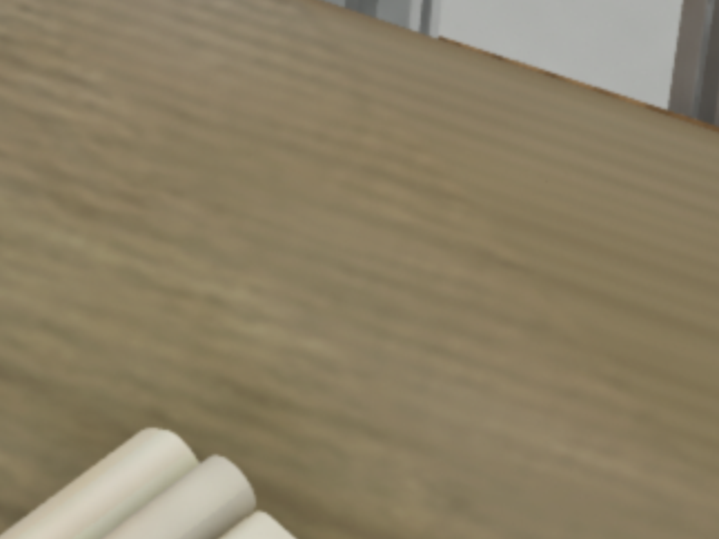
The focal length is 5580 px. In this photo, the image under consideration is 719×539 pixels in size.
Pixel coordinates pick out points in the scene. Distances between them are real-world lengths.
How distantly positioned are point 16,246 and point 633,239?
8.4cm

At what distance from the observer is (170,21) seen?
78.7cm

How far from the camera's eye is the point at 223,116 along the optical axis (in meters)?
0.777

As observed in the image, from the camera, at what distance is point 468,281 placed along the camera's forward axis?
760 mm

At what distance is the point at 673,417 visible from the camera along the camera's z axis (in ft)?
2.452

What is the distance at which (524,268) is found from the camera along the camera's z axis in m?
0.762

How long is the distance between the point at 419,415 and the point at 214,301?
0.109ft

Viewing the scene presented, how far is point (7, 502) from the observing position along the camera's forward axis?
2.406ft

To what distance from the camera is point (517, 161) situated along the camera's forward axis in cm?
77.4

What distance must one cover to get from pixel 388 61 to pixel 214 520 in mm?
112

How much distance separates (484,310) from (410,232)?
0.017 metres

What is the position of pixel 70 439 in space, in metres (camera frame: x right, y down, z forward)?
(-0.038, 0.023, 0.740)

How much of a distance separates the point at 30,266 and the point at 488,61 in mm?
74

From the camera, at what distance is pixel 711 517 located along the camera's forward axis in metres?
0.737

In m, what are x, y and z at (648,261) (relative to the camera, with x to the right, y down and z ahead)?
(0.040, -0.001, 0.764)

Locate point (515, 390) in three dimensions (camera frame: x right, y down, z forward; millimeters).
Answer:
(21, 16, 749)

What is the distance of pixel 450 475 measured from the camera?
0.739m
